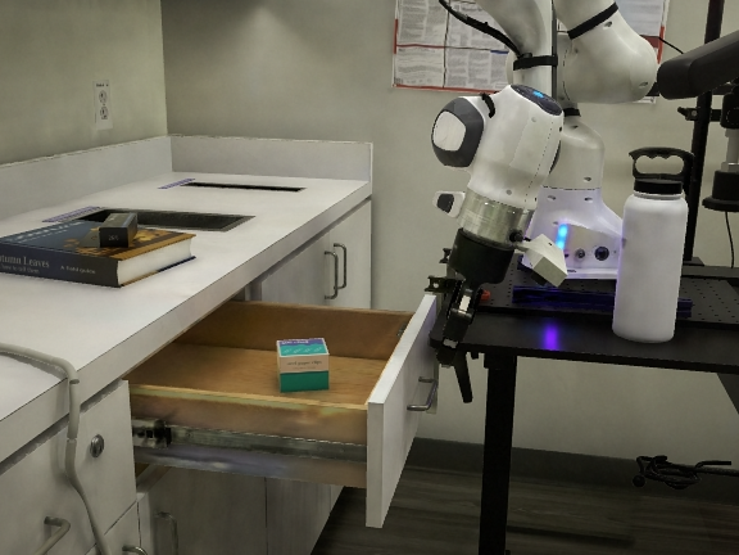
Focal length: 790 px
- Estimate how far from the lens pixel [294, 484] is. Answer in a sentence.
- In this image, the depth of pixel [294, 484] is roughly 5.4ft.
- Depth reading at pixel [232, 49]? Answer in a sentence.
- Relative to the camera, pixel [232, 49] sits at a depth of 7.2ft.
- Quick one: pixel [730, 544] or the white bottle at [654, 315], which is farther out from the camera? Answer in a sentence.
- Out of the white bottle at [654, 315] and pixel [730, 544], the one further from the camera is pixel [730, 544].
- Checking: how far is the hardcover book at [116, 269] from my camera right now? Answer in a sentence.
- The depth of the hardcover book at [116, 269] is 3.7ft.
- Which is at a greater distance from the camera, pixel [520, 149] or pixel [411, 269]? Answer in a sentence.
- Comparing how far pixel [520, 149] and pixel [411, 269] are from the camera, the farther is pixel [411, 269].
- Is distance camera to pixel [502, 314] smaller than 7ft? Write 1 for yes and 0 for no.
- 1
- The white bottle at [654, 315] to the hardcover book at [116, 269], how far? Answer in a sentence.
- distance from the white bottle at [654, 315] to the hardcover book at [116, 269] is roughly 2.5ft
